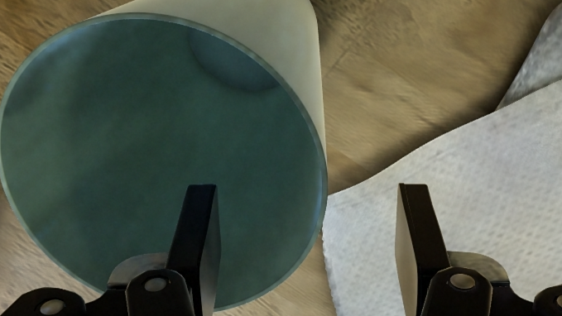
distance from point (3, 295) to point (252, 112) (centimetres): 18.5
distance from point (268, 280) to point (253, 165) (centimetres): 6.8
distance from point (79, 48) to point (20, 117) (centimetres): 2.7
point (159, 244) camera range (centimetres): 24.0
greater camera distance (point (268, 280), point (3, 295)): point (3, 295)
more distant of point (20, 117) / point (252, 112): point (252, 112)
point (253, 165) range from camera (centimetres): 27.3
point (79, 48) distance to camera (centimetres): 22.0
